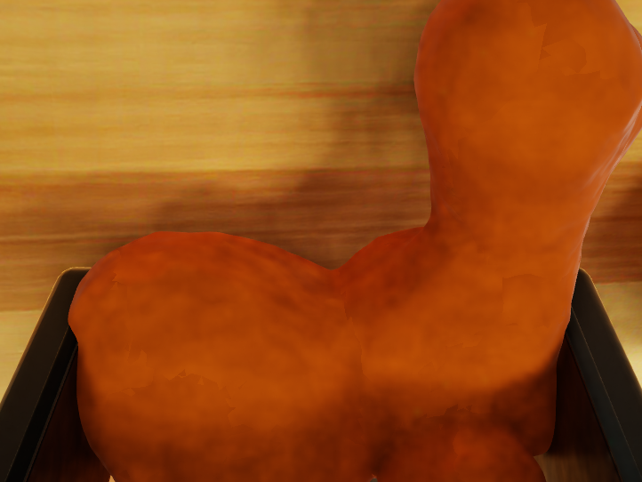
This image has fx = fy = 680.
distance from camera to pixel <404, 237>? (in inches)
approx. 3.3 in
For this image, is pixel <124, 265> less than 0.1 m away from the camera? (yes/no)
yes
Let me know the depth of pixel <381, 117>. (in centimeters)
approx. 9.9 cm
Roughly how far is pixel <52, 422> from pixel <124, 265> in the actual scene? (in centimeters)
approx. 1.8 cm
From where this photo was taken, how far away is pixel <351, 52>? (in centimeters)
approx. 9.0 cm
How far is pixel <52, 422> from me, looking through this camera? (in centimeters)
approx. 6.7 cm
